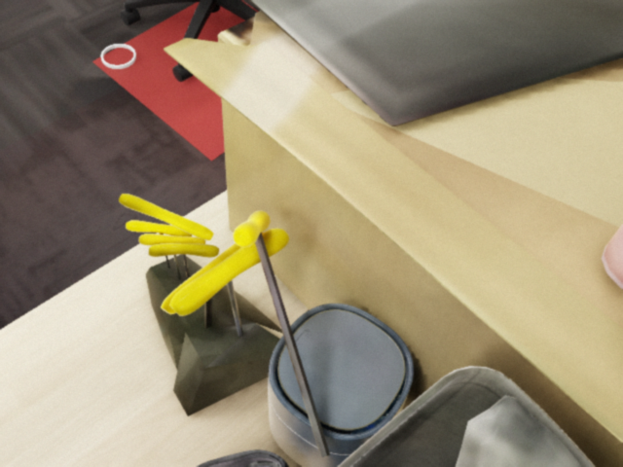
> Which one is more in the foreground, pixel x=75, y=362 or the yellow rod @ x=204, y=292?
the yellow rod @ x=204, y=292
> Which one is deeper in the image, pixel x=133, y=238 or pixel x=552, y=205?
pixel x=133, y=238
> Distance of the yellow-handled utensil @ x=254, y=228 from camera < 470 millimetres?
nope
